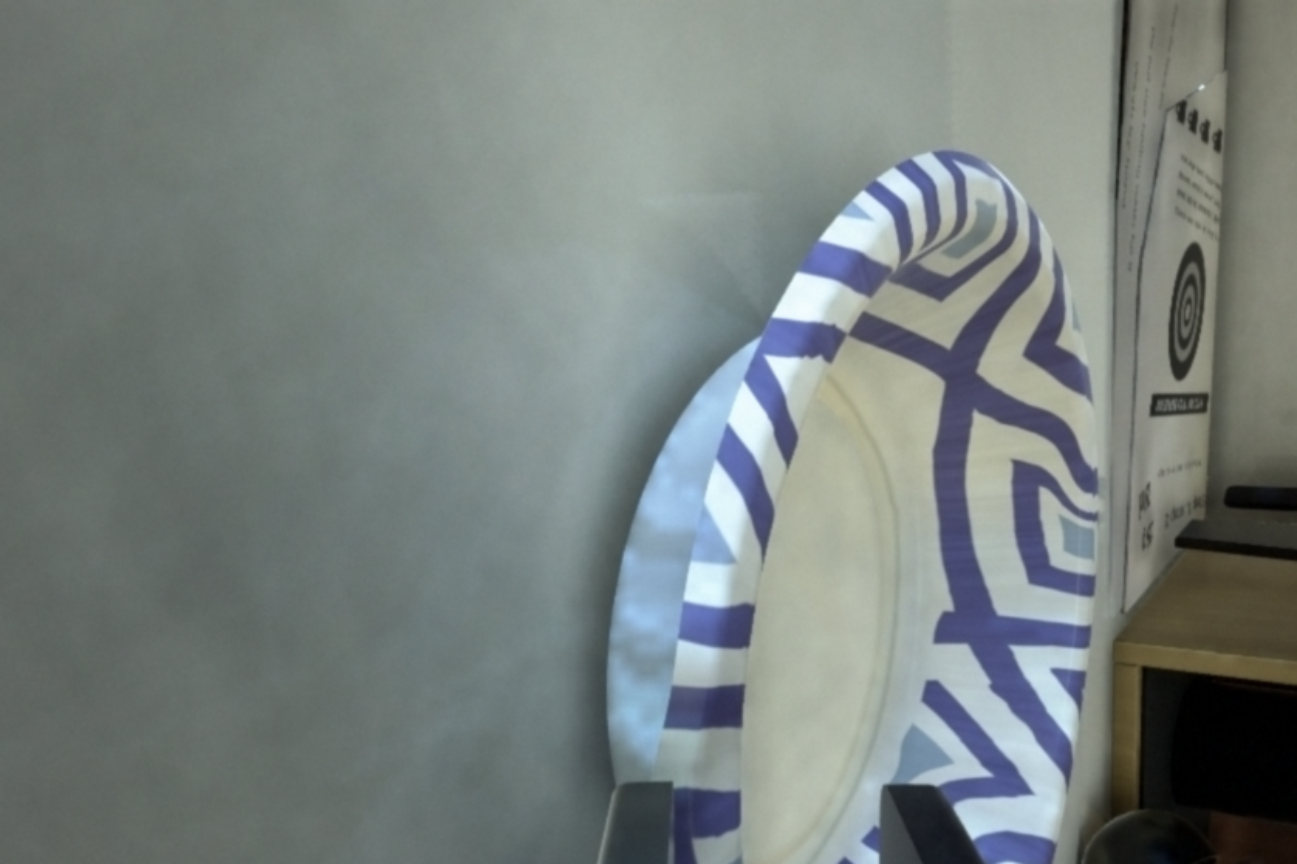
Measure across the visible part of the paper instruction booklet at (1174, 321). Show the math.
Real size ≈ 15.5 cm
Edge pixels: (1162, 569), (1186, 97)
Apparent size = √((1186 - 1162)² + (569 - 97)²) = 473 px
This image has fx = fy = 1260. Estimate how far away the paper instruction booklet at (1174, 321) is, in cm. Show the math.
Distance = focal length × real size / apparent size = 1260 × 15.5 / 473 = 41.3 cm
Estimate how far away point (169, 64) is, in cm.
11.4
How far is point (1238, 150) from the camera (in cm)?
45.0
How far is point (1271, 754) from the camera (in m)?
0.431
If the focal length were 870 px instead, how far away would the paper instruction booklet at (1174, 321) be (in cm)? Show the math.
Distance = focal length × real size / apparent size = 870 × 15.5 / 473 = 28.5 cm
